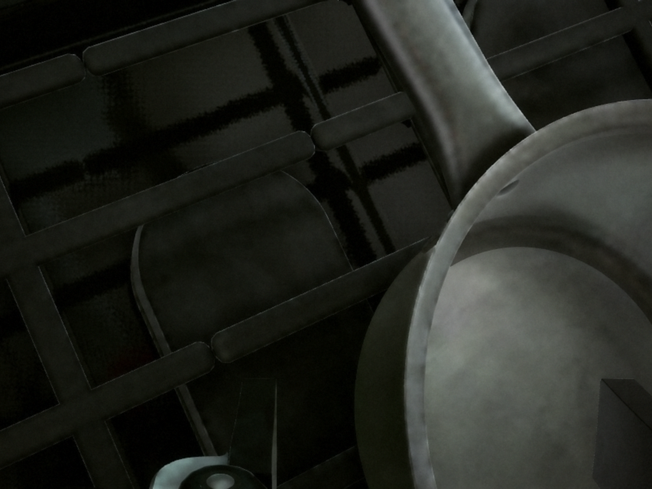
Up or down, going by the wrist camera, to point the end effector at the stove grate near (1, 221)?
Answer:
Up, toward the stove grate near (1, 221).
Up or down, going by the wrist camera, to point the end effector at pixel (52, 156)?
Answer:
Up, toward pixel (52, 156).
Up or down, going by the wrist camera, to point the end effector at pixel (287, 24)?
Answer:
Up, toward pixel (287, 24).
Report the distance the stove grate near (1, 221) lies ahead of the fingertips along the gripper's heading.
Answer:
8.5 cm.
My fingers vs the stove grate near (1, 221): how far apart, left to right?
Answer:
11.7 cm to the left, roughly.
